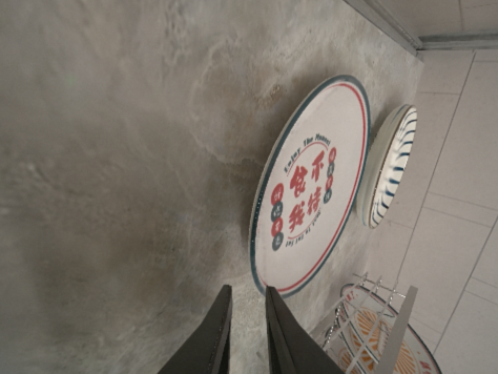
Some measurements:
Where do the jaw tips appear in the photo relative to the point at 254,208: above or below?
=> Below.
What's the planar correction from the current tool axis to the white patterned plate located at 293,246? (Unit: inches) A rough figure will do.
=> 2 to the right; 2 down
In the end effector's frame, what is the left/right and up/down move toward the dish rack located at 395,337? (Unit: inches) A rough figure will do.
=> 7 to the right; 7 down
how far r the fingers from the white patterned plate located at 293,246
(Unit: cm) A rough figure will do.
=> 12
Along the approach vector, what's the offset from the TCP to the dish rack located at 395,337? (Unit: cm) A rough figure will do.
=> 10
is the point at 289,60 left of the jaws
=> Nope.
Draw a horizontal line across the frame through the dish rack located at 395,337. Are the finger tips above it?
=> Yep.
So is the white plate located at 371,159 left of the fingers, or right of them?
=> right
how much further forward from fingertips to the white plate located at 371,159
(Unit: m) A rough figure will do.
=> 0.22
